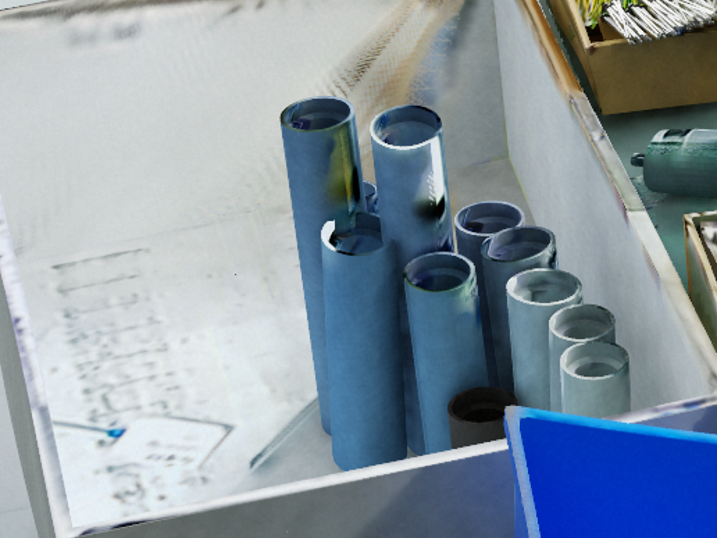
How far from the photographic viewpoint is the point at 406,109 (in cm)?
455.3

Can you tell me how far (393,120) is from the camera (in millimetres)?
4557

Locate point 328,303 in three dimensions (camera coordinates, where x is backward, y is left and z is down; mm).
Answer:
(-4578, 30, 35)

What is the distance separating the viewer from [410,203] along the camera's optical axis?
14.825ft

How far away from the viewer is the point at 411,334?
14.895 ft

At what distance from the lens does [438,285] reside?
455.4 cm

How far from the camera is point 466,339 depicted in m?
4.523

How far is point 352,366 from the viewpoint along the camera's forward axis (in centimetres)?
458.8

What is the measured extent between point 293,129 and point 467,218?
21.3 centimetres

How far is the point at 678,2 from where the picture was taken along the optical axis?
4.788m

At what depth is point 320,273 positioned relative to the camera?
15.157ft

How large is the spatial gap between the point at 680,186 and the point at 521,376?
25.2 cm

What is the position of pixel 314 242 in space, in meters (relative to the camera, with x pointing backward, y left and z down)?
(-4.602, 0.044, -0.027)

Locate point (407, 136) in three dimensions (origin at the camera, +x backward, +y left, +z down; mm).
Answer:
(-4559, -49, -131)
